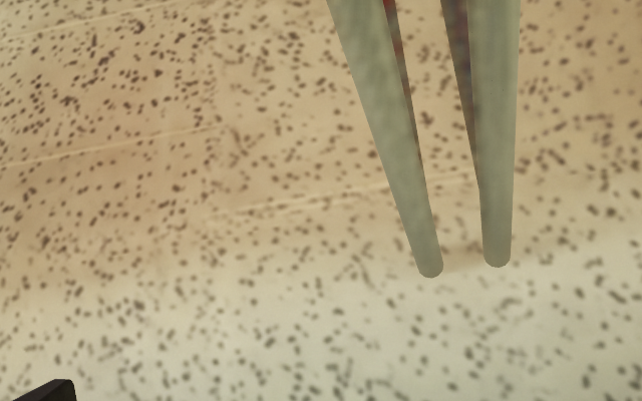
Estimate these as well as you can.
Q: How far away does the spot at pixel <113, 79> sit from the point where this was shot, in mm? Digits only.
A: 962
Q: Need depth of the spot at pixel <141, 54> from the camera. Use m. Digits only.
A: 0.968
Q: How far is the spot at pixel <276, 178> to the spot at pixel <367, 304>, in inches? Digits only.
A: 7.5
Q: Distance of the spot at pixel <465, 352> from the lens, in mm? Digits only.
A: 719
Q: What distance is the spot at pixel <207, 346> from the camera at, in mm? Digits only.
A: 784
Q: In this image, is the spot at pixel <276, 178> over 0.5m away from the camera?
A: Yes.
